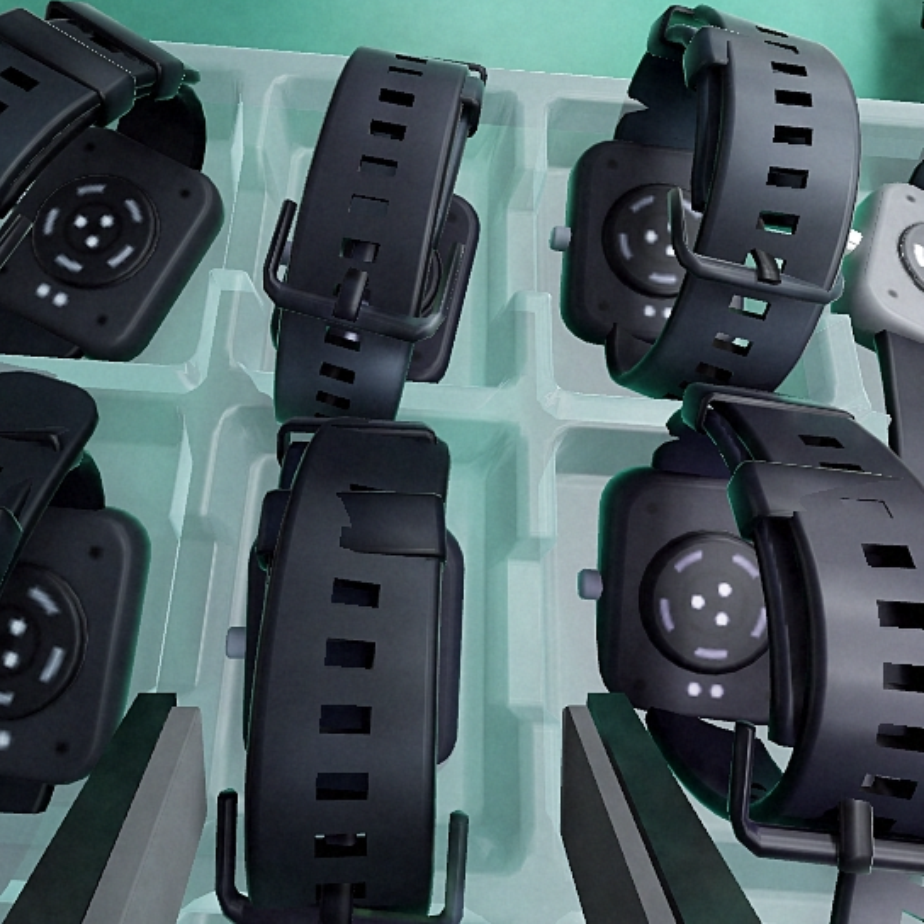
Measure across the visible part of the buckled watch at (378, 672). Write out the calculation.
Actual size ≈ 3.6 cm
Opposite edges: (244, 668), (460, 675)
Size in the image = sqrt((460 - 244)^2 + (675 - 668)^2) = 216 px
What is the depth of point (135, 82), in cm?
11.9
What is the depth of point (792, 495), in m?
0.093
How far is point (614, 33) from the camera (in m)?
0.195
